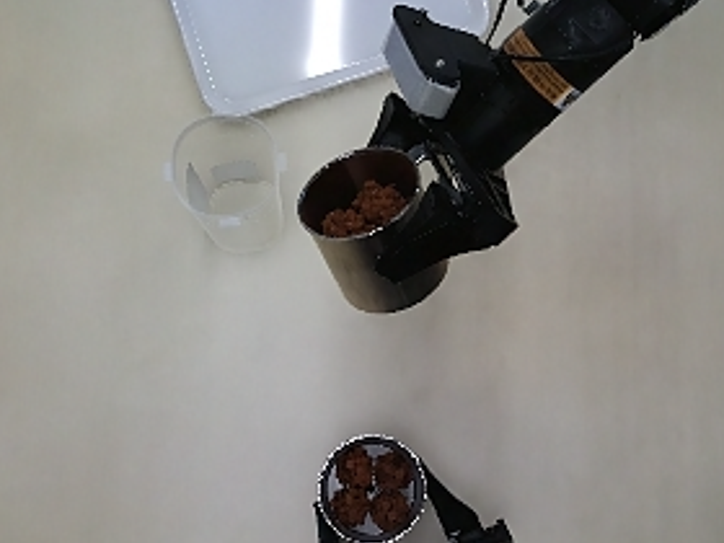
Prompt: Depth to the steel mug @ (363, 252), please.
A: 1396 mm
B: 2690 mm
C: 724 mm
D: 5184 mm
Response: C

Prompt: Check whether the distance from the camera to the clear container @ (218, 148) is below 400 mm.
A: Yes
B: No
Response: B

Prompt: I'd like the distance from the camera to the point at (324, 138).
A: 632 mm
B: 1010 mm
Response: B

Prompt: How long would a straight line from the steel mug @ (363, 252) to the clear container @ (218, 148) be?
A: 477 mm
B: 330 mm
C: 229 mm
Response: C

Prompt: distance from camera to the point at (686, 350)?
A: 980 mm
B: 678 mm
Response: A

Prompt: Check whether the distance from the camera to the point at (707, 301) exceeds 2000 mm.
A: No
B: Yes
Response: A

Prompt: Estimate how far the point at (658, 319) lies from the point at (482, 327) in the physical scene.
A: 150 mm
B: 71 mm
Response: A

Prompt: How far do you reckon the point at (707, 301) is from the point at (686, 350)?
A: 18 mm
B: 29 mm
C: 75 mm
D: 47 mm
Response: D

